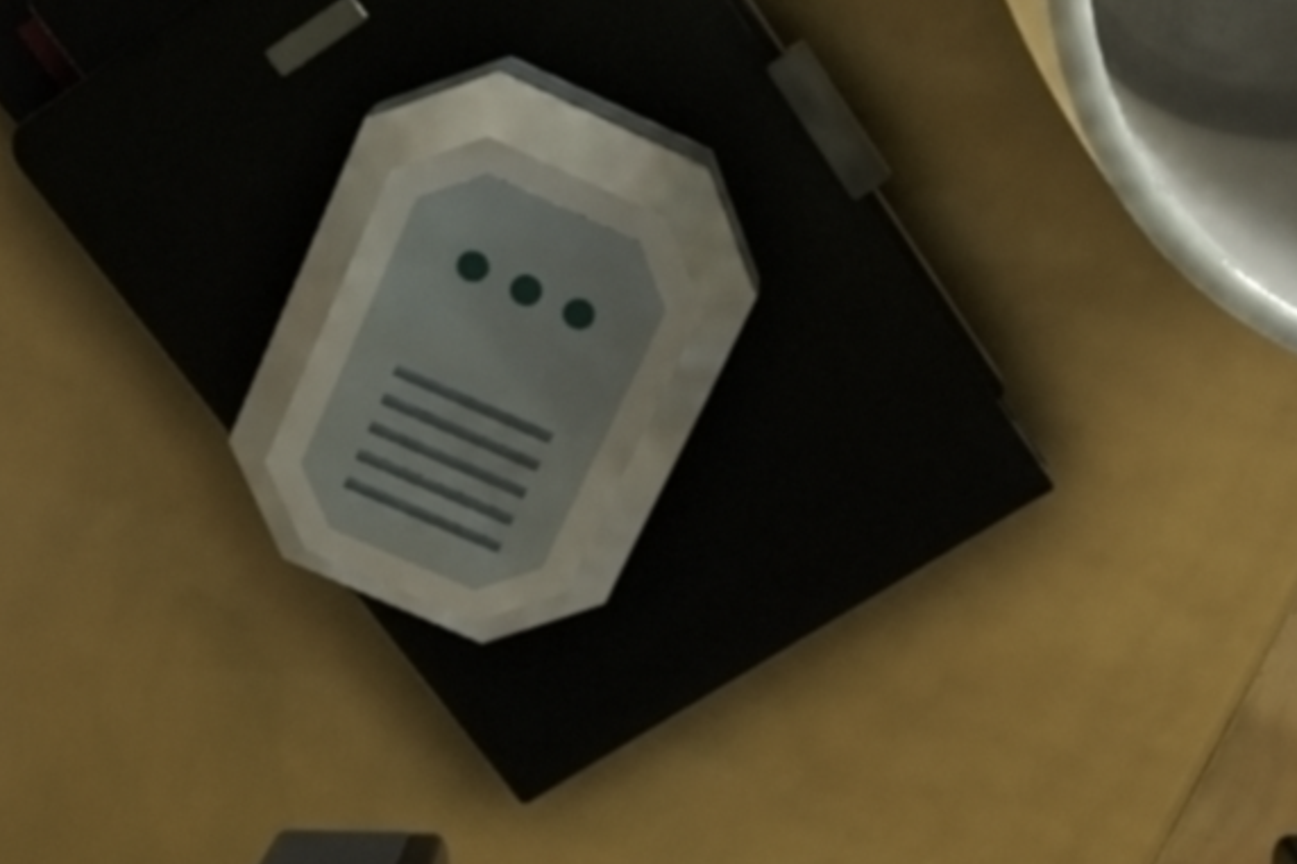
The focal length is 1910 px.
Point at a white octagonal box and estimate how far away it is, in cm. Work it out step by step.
Location: (456, 434)
Edge pixels: (380, 598), (609, 102)
Apparent size = sqrt((609 - 380)^2 + (598 - 102)^2) = 546 px
True size ≈ 6.0 cm
Distance = focal length * true size / apparent size = 1910 * 6.0 / 546 = 21.0 cm
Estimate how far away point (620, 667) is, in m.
0.234
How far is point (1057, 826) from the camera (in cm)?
25.9
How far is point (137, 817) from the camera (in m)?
0.259
